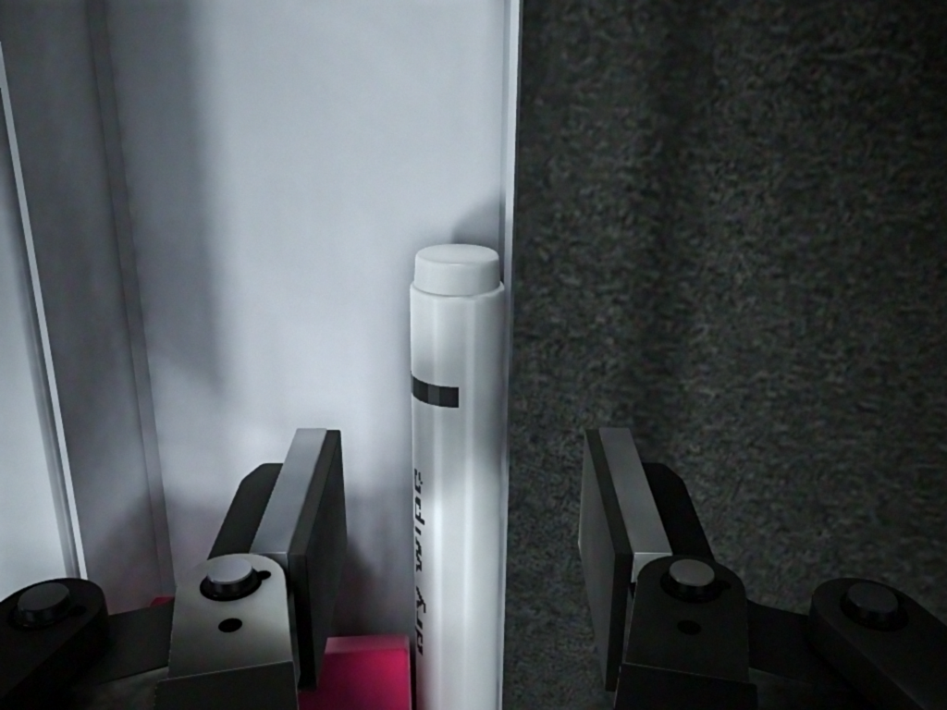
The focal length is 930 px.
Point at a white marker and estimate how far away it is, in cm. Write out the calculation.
Position in the image: (444, 446)
Endpoints: (413, 477), (500, 477)
Span in the image = 500 - 413 = 87 px
Physical span ≈ 1.5 cm
Distance from the camera = focal length × physical span / span in the image = 930 × 1.5 / 87 = 16.0 cm
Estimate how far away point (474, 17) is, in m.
0.140
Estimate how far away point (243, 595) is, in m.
0.106
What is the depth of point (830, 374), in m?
0.819
